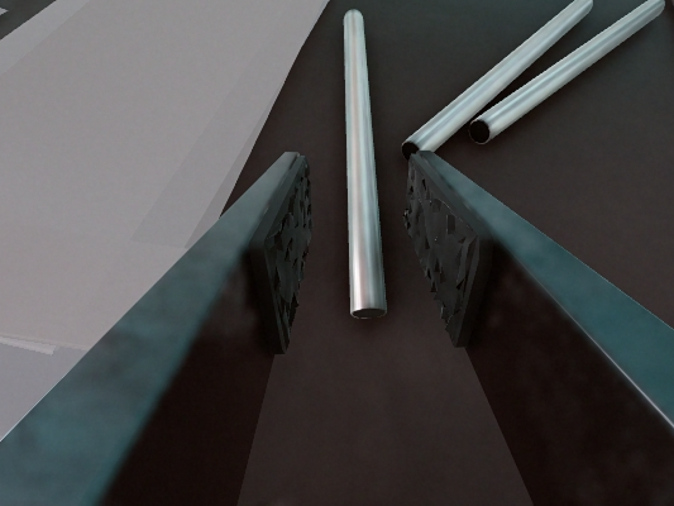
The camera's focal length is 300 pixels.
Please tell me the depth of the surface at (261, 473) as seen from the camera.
It's roughly 81 millimeters from the lens.
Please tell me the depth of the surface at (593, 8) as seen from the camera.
Maybe 185 millimeters.
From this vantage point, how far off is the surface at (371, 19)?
Around 186 millimeters.
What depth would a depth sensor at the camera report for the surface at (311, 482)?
Looks like 80 millimeters.
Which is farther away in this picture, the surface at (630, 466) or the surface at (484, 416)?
The surface at (484, 416).
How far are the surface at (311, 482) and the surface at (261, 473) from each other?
14 millimeters or so.
